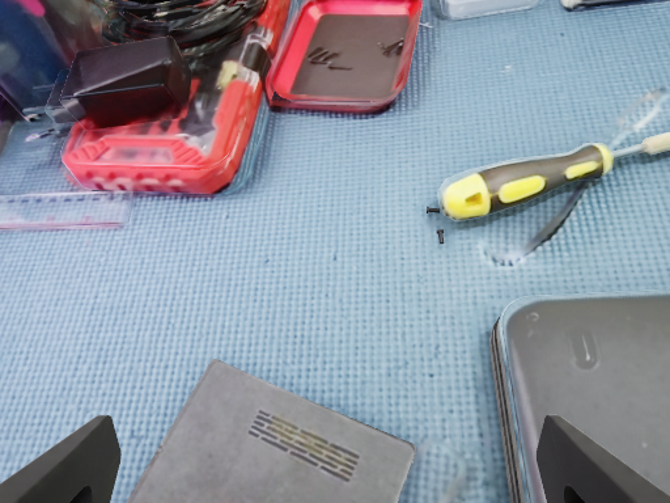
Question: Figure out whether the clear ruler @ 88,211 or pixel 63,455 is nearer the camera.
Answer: pixel 63,455

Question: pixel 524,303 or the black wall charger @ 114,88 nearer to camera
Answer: pixel 524,303

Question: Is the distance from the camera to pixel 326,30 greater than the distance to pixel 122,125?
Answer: yes

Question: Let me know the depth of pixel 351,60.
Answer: 345 millimetres

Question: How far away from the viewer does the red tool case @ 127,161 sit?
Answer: 302 millimetres

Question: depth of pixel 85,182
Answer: 320 millimetres

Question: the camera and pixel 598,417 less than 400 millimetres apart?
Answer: yes

